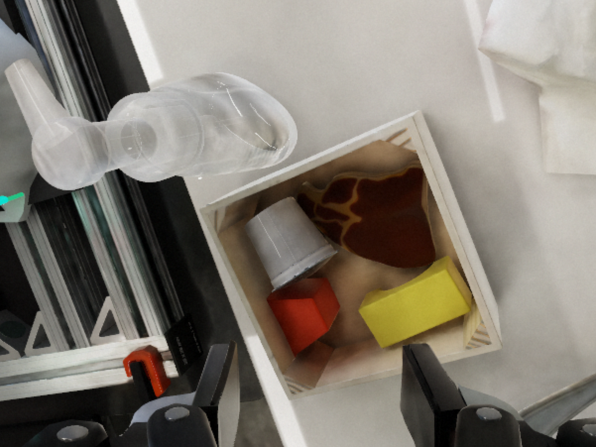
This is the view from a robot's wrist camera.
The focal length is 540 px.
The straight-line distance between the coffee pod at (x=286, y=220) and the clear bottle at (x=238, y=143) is 0.071 metres.
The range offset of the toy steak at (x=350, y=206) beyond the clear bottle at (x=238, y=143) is 0.068 metres.
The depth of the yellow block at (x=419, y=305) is 0.321 metres.
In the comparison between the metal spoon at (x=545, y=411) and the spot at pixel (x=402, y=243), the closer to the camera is the metal spoon at (x=545, y=411).
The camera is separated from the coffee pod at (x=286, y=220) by 0.325 metres.
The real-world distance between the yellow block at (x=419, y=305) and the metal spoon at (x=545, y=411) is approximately 0.088 metres.
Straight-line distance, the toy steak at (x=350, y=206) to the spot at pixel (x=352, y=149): 0.065 metres.
